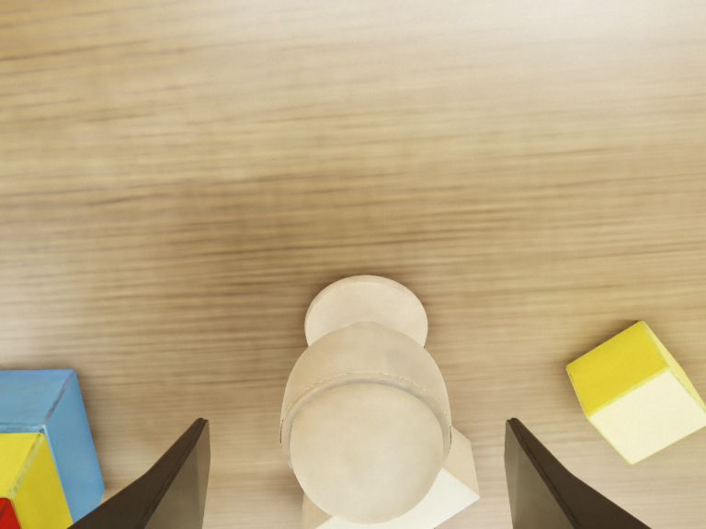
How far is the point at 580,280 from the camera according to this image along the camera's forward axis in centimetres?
23.0

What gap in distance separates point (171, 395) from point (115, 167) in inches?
3.53

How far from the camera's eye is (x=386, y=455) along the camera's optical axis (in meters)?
0.17

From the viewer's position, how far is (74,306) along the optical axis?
239 millimetres

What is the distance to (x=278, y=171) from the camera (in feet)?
0.70

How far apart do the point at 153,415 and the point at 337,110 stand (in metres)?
0.14

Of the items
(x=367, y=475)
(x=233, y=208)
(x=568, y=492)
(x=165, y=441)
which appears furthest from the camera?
(x=165, y=441)

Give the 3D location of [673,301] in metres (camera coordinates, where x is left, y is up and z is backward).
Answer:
(-0.107, -0.012, -0.234)

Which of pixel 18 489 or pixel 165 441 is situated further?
pixel 165 441

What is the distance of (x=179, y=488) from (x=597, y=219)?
148 millimetres

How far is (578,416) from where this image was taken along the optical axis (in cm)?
25.9

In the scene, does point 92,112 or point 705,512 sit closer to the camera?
point 92,112

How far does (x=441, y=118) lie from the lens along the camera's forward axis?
204mm

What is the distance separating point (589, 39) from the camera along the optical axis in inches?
7.59

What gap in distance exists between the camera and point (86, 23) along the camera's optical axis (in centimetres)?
19.3

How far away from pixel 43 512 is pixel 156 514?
0.12 metres

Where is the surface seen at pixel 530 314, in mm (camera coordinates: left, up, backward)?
(-60, -17, -237)
